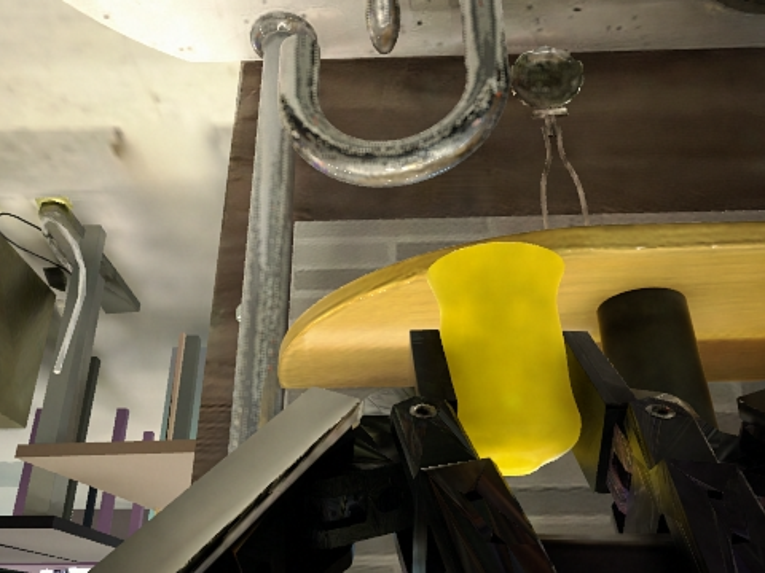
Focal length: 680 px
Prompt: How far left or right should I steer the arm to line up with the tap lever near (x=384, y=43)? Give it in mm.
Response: 24 mm to the left

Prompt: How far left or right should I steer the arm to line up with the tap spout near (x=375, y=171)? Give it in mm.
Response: 30 mm to the left

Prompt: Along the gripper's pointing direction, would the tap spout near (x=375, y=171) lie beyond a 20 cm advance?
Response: no

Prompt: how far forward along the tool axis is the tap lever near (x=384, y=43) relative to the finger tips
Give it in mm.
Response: 219 mm

